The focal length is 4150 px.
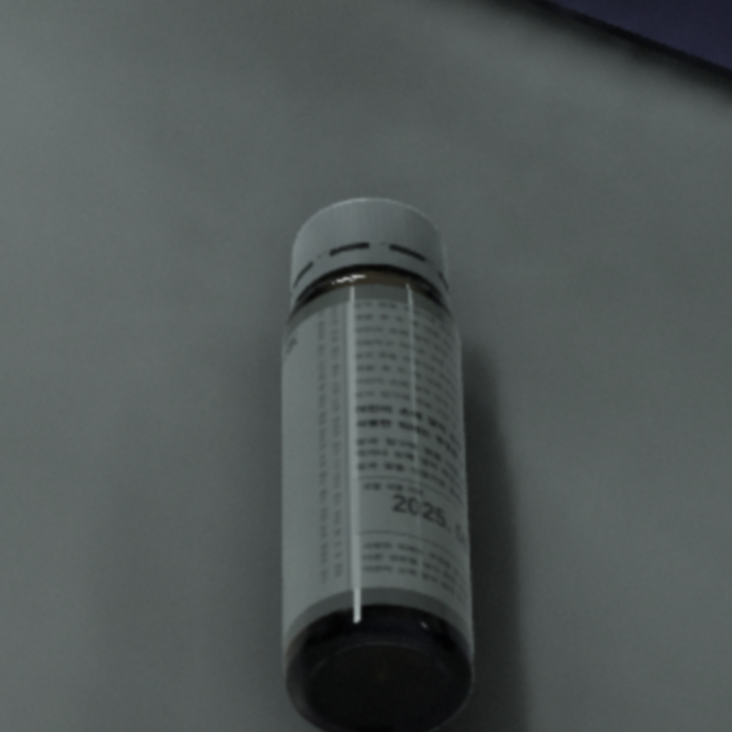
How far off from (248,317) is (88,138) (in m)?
0.043

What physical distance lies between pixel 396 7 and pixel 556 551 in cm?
11.0

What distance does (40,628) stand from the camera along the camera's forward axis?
0.539m

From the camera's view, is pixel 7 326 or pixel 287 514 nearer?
pixel 287 514

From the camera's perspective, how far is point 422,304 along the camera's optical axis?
0.547 meters

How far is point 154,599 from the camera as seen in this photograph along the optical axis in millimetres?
542

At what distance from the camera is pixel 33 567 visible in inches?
21.51

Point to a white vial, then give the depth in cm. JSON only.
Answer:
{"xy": [372, 457], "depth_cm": 52.6}

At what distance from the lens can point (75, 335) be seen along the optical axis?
1.887 ft

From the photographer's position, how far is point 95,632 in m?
0.538

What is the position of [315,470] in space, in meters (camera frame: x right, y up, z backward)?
(-0.006, -0.013, -0.528)

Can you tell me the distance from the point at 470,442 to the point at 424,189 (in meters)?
0.050

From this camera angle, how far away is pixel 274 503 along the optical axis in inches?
21.79

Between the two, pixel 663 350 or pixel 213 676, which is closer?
pixel 213 676

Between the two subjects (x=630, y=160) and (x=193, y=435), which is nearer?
(x=193, y=435)

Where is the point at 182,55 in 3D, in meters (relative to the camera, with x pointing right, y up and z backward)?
(-0.027, 0.046, -0.614)

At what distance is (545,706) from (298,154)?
0.353 feet

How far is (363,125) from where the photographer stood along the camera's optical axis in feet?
1.981
